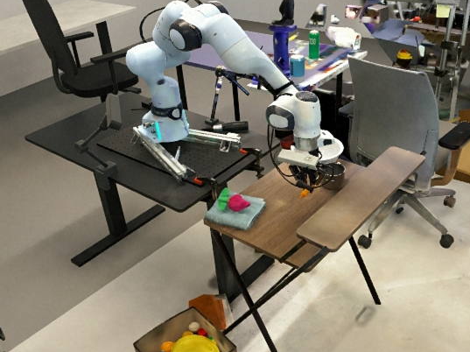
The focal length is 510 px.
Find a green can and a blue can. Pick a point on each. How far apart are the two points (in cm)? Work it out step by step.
Green can: pixel (316, 50), depth ≈ 290.1 cm
Blue can: pixel (297, 59), depth ≈ 256.3 cm
Gap in the image plane ≈ 17.5 cm
Depth gap = 290.1 - 256.3 = 33.8 cm
Total distance = √(gap in the image plane² + depth gap²) = √(17.5² + 33.8²) = 38.1 cm
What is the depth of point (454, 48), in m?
3.093
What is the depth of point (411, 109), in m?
2.293
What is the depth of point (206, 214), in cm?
177.0
